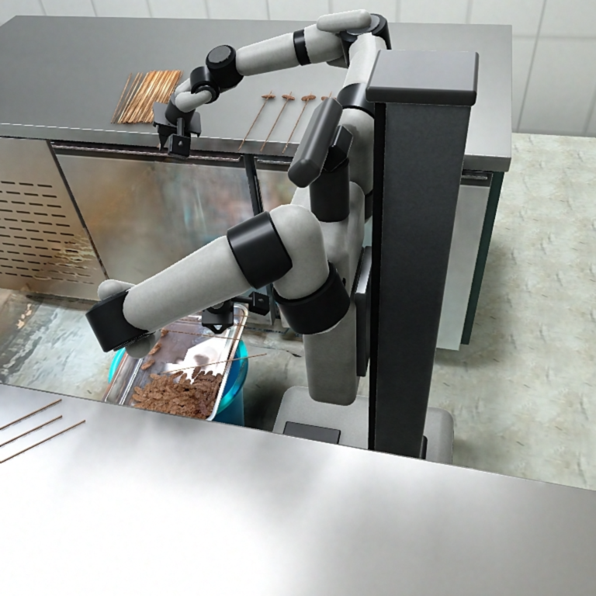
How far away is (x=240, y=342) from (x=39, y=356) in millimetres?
867

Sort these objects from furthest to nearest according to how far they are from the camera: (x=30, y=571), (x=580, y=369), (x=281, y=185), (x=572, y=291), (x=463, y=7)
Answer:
1. (x=463, y=7)
2. (x=572, y=291)
3. (x=580, y=369)
4. (x=281, y=185)
5. (x=30, y=571)

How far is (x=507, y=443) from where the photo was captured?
1.706 m

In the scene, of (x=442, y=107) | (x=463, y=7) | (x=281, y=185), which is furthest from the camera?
(x=463, y=7)

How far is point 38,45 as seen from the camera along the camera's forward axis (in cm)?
195.8

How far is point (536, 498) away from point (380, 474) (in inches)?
7.96

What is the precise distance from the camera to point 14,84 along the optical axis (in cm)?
175.8

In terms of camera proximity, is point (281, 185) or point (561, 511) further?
point (281, 185)

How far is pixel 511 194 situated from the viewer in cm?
251.5

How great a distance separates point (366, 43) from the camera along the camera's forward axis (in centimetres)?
101.5

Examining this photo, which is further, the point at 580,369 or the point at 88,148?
the point at 580,369

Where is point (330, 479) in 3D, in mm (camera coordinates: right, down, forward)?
(44, 248, 803)

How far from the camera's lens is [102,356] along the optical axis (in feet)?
6.676

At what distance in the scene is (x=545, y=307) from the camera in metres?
2.056

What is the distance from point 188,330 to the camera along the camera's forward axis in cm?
165.4

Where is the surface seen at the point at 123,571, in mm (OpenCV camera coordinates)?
(-220, 344, 738)

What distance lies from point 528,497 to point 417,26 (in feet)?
5.043

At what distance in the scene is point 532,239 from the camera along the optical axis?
230.7cm

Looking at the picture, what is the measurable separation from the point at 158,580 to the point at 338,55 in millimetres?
931

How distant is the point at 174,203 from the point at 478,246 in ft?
2.739

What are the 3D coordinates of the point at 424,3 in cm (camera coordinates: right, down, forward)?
(54.7, -126.9, 252.8)

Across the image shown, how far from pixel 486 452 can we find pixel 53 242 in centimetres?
149.3
